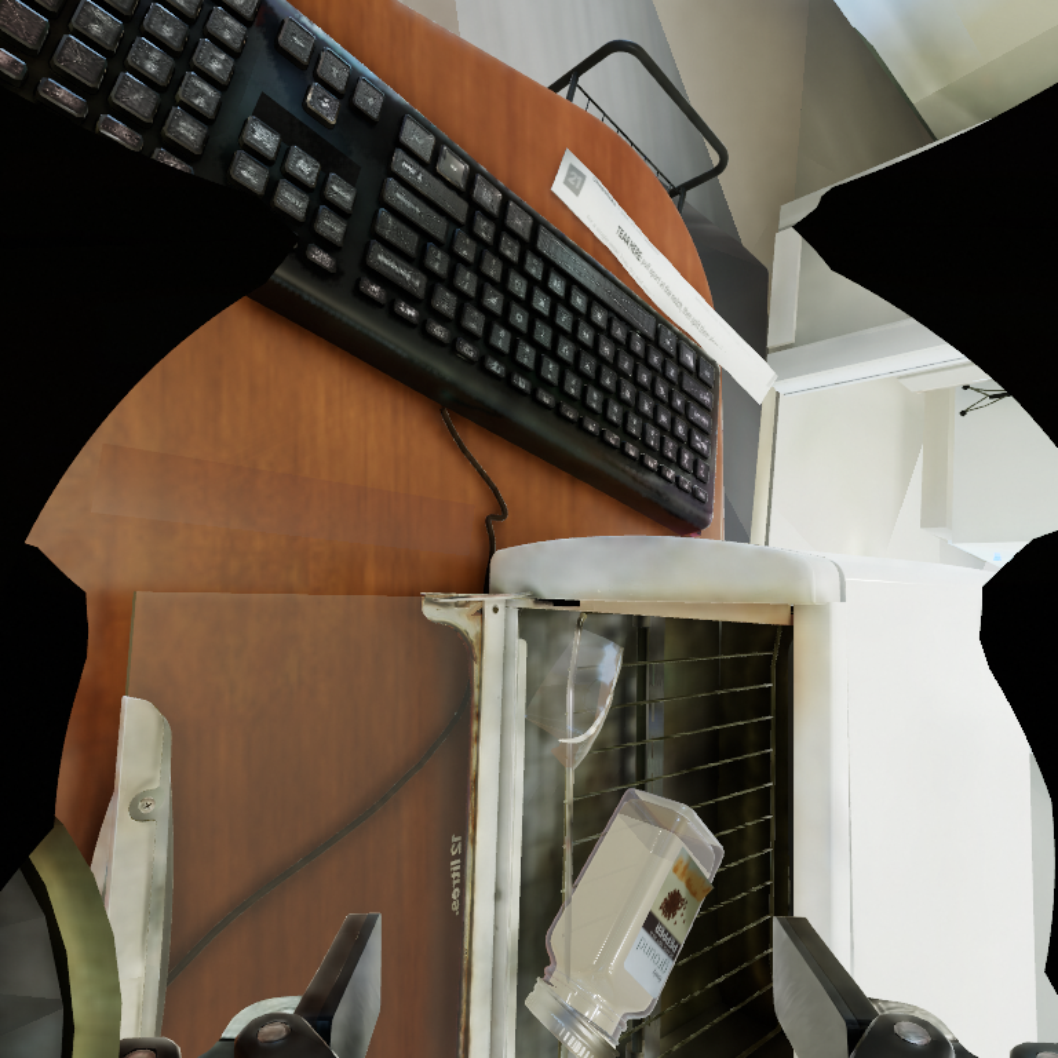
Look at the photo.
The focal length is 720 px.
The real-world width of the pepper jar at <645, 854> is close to 0.05 m.
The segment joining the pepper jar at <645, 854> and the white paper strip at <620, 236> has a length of 0.38 m.
